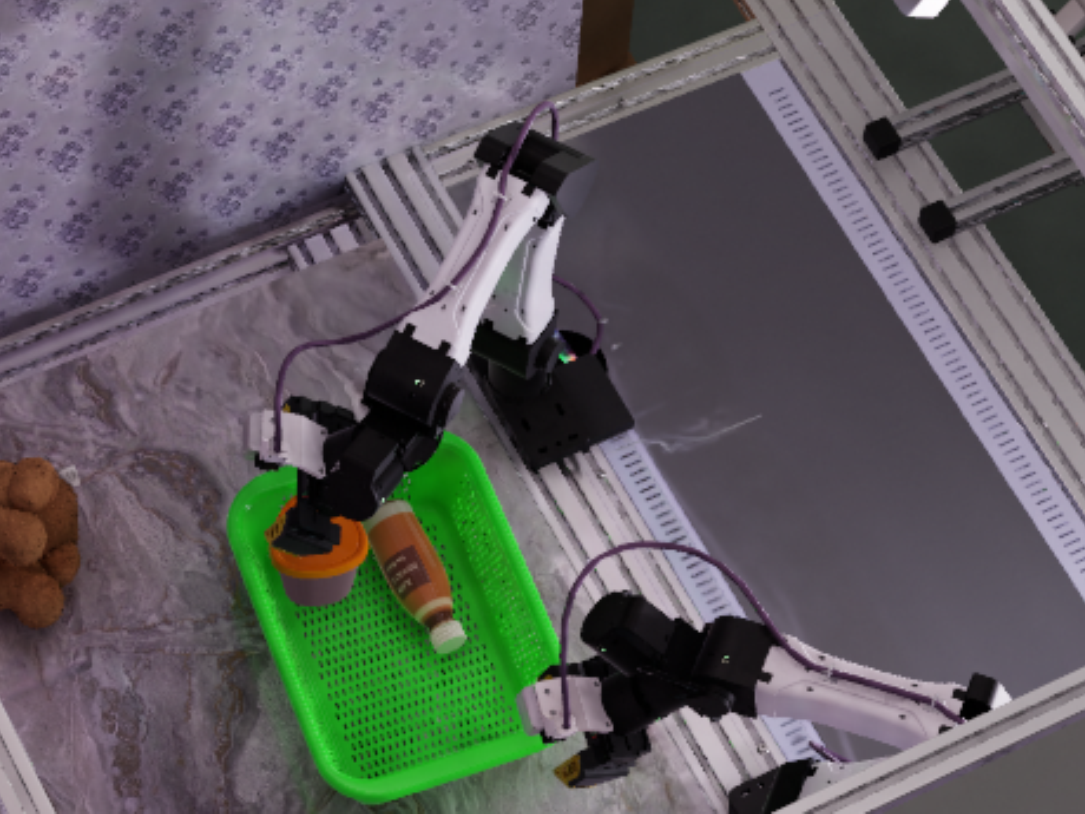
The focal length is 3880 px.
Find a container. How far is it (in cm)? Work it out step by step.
Position in the image: (298, 595)
Opposite edges: (283, 589), (351, 585)
Span in pixels = sqrt((351 - 283)**2 + (589 - 585)**2) = 68 px
Physical span ~ 6.7 cm
Depth = focal length * physical span / span in pixels = 3880 * 6.7 / 68 = 382.3 cm
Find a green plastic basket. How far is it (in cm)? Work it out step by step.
Position in the image: (331, 753)
Opposite edges: (273, 661), (525, 564)
Span in pixels = sqrt((525 - 273)**2 + (661 - 564)**2) = 270 px
Physical span ~ 26.8 cm
Depth = focal length * physical span / span in pixels = 3880 * 26.8 / 270 = 385.1 cm
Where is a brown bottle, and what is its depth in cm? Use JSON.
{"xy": [392, 548], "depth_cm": 387.9}
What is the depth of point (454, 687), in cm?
386.3
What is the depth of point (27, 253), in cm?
400.1
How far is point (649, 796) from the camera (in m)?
3.82
